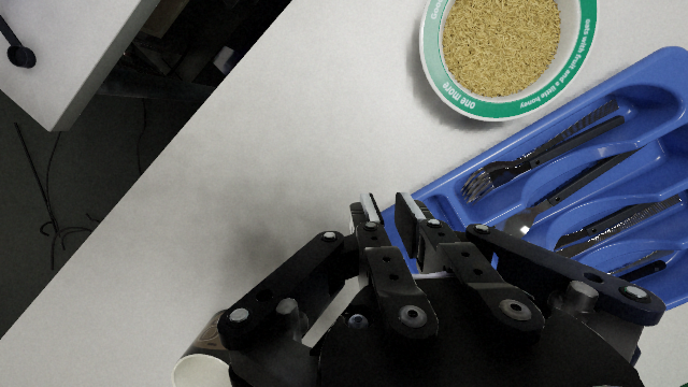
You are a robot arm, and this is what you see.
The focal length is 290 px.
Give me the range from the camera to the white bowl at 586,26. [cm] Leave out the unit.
27.2

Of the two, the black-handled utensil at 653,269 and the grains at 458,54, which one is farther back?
black-handled utensil

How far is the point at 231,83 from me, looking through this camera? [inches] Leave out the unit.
13.9

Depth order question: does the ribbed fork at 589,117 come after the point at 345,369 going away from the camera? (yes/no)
Yes

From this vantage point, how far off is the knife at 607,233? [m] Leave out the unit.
0.362

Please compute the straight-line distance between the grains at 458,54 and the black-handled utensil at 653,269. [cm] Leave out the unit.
37.1

